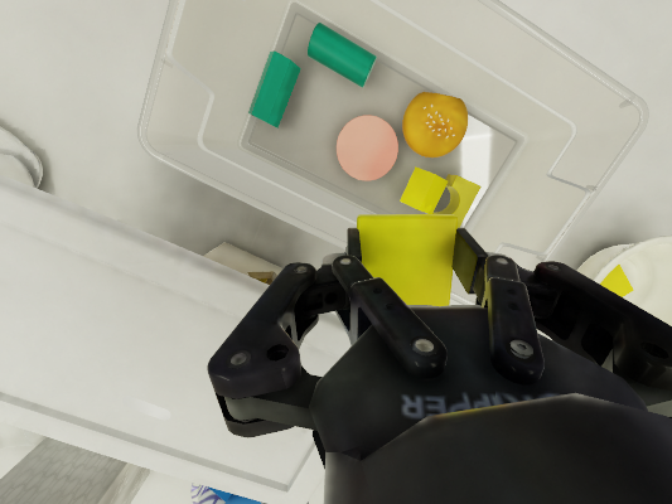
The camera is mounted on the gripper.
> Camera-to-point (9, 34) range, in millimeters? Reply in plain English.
305mm or so.
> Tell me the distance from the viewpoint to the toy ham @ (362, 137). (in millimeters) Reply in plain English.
Its depth is about 301mm.
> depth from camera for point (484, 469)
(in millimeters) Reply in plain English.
35mm, roughly.
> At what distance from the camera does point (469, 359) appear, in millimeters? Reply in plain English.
77mm.
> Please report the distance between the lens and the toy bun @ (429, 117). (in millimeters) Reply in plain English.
Around 284mm.
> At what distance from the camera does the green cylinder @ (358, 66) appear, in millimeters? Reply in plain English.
Approximately 267mm.
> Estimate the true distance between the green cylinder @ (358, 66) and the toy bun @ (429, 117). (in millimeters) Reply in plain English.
Close to 84mm.
